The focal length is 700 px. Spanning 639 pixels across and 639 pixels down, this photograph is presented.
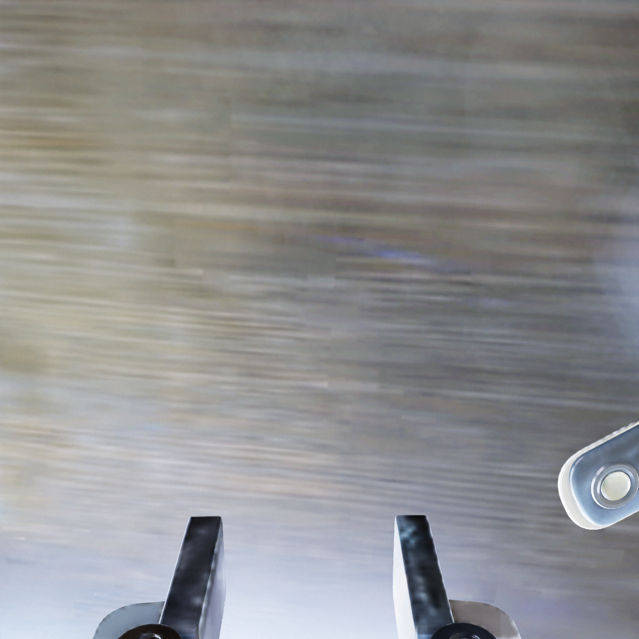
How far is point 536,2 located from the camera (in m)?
0.203

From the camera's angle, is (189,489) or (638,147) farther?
(189,489)

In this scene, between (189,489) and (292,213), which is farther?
(189,489)

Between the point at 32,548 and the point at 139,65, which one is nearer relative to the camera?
the point at 139,65

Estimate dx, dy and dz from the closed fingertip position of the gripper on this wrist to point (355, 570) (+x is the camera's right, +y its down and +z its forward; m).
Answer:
(0.017, 0.047, 0.117)

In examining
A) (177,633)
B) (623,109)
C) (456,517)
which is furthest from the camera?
(456,517)

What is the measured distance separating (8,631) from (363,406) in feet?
0.605

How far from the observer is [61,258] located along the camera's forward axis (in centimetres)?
23.7

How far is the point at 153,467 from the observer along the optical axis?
26.4cm

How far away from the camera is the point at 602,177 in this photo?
21.9 cm

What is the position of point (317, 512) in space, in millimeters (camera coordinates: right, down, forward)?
(-1, 74, 268)

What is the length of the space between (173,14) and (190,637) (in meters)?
0.172

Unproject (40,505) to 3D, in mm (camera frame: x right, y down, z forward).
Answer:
(-109, 73, 273)

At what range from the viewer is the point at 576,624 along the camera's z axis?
28.0 cm

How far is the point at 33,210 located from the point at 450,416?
0.160m

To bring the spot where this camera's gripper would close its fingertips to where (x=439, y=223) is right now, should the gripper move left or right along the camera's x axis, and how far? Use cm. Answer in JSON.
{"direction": "right", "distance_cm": 4.1}

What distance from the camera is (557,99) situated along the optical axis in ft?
0.695

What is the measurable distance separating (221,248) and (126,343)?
5.0 cm

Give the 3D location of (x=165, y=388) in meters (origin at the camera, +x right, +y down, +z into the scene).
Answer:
(-0.056, 0.025, 0.252)

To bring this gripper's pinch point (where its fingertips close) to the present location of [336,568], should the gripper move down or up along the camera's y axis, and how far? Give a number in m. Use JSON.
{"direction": "down", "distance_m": 0.046}

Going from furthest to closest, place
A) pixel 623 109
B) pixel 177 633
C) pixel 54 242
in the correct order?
pixel 54 242 → pixel 623 109 → pixel 177 633

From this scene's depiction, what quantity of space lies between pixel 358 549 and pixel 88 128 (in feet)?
0.598

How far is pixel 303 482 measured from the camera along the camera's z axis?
10.36 inches

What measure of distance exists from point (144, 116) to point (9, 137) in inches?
1.76

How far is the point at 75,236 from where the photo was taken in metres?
0.234

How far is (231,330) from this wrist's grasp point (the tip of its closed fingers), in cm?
10.1

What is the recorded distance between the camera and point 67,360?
0.821 feet
